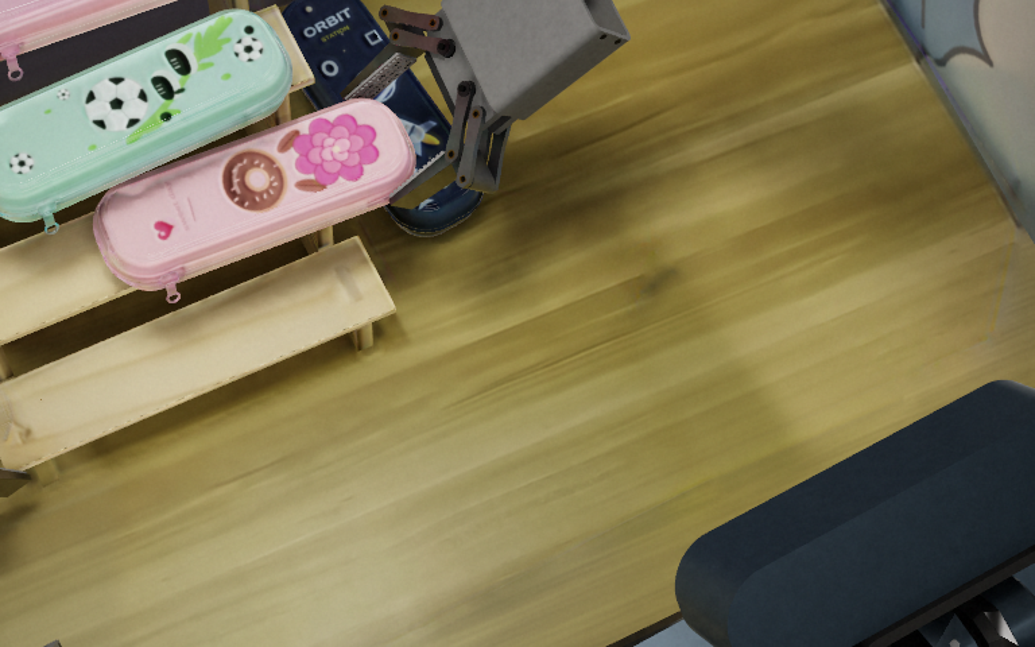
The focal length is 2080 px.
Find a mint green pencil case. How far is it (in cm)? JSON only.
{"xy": [185, 95], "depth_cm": 134.3}
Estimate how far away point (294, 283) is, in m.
1.473
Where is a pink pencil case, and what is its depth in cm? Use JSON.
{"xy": [306, 166], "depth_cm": 139.4}
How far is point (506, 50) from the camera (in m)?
1.346
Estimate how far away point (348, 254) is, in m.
1.484
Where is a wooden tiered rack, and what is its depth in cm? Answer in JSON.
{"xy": [123, 370], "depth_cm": 143.9}
